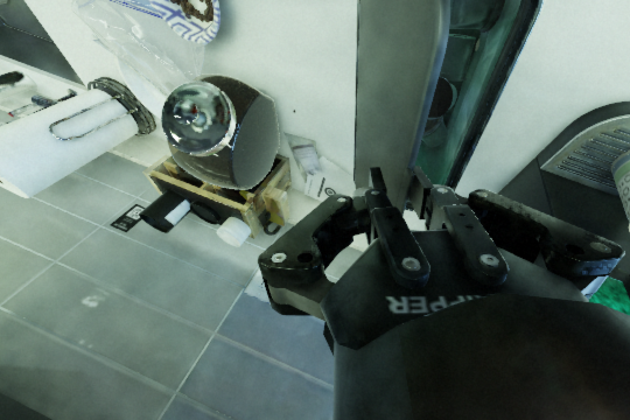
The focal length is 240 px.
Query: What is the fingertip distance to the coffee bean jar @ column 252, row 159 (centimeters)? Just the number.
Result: 41
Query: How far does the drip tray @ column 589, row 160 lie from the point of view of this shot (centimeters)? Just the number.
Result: 36
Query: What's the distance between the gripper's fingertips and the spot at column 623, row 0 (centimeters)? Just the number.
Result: 36
